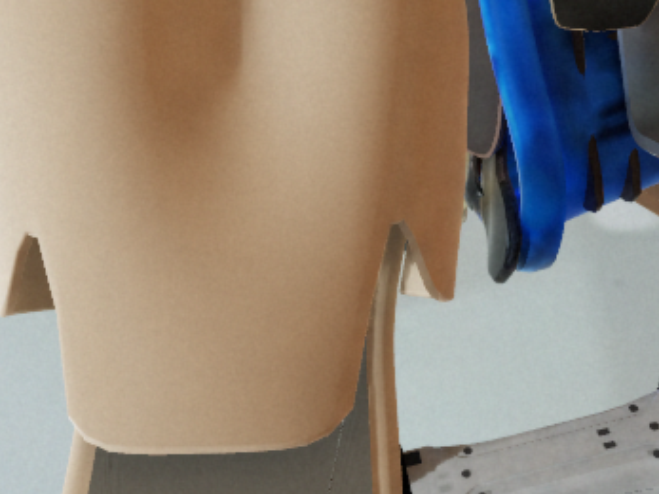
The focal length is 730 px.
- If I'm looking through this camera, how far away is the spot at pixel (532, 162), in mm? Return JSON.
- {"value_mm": 523}
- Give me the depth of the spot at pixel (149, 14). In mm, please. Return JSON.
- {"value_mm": 111}
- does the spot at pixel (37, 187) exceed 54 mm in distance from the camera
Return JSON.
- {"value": true}
